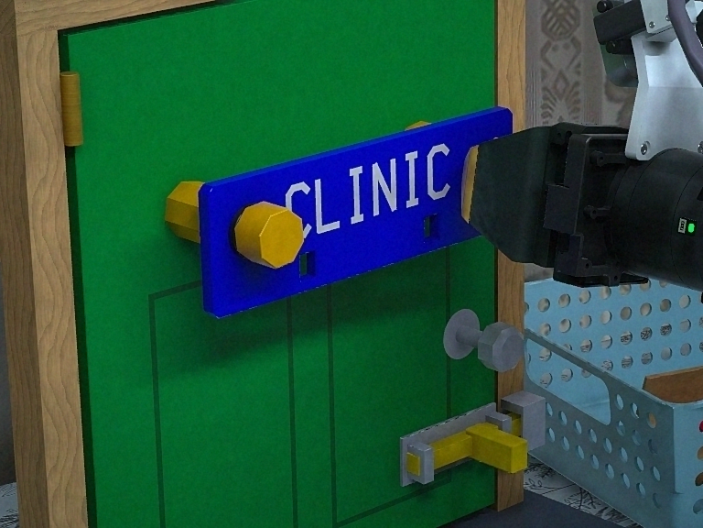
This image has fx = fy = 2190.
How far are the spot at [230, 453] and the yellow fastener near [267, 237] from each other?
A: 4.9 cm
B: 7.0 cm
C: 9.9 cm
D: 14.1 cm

D

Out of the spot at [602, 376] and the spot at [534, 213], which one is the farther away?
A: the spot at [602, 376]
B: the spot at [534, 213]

A

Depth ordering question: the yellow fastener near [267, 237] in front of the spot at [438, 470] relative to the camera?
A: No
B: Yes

B

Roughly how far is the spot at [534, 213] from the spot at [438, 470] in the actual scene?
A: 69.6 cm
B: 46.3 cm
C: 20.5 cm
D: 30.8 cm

C

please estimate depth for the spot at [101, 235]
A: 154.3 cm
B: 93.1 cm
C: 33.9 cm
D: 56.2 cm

B

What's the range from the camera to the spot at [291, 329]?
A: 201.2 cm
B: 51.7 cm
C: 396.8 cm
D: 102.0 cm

D

